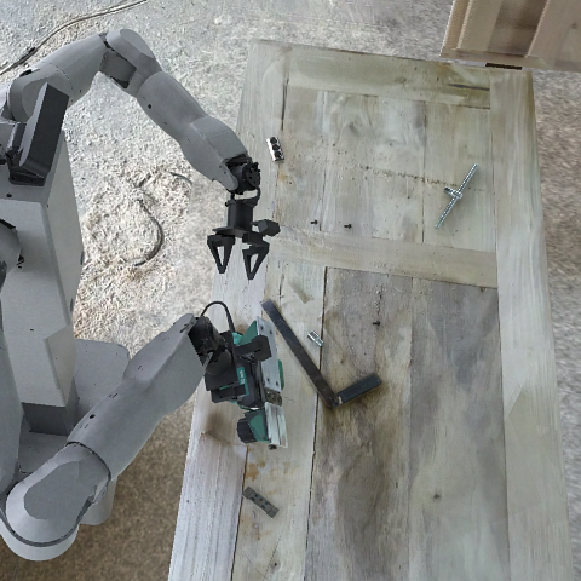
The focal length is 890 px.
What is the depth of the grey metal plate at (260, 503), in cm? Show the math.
True size ≈ 8.1 cm
Edge pixels: (244, 490), (275, 514)
Size in the image = sqrt((275 - 244)^2 + (514 - 490)^2) = 39 px
Depth = focal length * true size / size in the image = 890 * 8.1 / 39 = 184.8 cm
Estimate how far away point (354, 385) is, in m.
2.002
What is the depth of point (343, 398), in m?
1.984
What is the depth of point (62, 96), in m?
1.497
